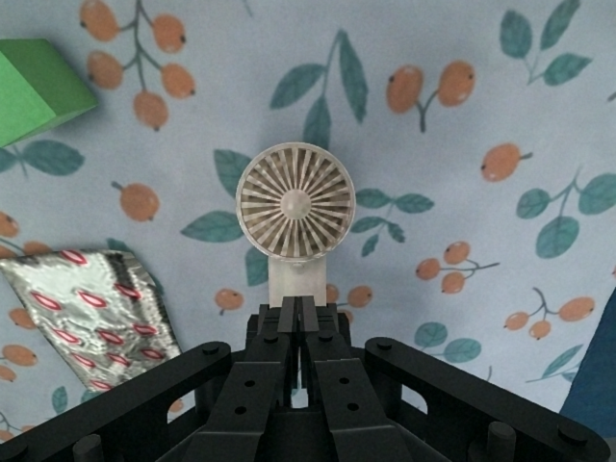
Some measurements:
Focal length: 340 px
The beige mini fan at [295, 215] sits 0.179 m from the camera.
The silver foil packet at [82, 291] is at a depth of 0.256 m.
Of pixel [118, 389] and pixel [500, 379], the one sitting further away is pixel [500, 379].
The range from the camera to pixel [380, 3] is 0.176 m.
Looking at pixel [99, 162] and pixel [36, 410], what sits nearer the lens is pixel [99, 162].
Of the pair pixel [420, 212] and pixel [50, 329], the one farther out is pixel [50, 329].
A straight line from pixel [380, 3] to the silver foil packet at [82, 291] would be 0.275 m long.
